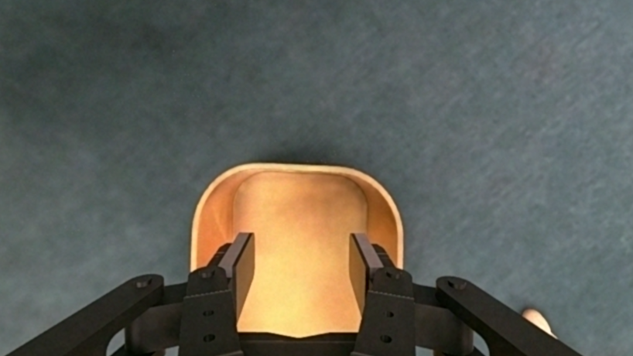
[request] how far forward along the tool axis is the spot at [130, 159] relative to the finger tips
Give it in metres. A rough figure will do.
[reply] 0.08 metres.
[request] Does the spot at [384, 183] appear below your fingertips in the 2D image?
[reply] No.
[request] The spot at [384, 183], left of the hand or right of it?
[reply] Right.
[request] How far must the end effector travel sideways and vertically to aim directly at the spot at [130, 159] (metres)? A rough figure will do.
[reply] Left: 0.12 metres, up: 0.03 metres.
